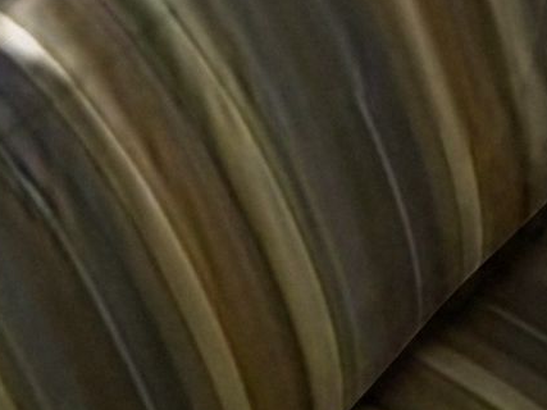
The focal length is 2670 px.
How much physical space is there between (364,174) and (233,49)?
0.13 metres

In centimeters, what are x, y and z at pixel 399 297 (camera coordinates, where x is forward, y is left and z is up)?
(162.5, -7.6, -5.6)

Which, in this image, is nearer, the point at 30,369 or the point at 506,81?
the point at 30,369

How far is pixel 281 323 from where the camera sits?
1.56m

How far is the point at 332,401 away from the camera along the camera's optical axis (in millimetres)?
1624

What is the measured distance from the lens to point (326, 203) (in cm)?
155.6

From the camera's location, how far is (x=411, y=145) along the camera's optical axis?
5.211ft

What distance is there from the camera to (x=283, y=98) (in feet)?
4.99

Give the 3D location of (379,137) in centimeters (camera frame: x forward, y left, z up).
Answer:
(157.1, -6.2, 4.0)

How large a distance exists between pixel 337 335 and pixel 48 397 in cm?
21.8

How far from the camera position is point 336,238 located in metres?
1.57

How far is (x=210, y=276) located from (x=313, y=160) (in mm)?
92

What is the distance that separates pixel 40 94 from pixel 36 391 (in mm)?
160

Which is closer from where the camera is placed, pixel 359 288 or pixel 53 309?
pixel 53 309

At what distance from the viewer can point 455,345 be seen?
1692 mm

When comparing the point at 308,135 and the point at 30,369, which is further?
the point at 308,135

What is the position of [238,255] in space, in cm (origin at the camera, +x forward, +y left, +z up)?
(152.4, 2.0, -2.9)

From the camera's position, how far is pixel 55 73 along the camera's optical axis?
144.5 cm

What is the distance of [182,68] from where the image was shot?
4.861ft

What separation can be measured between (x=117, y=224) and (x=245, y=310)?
110 millimetres

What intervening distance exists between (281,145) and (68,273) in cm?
15.7
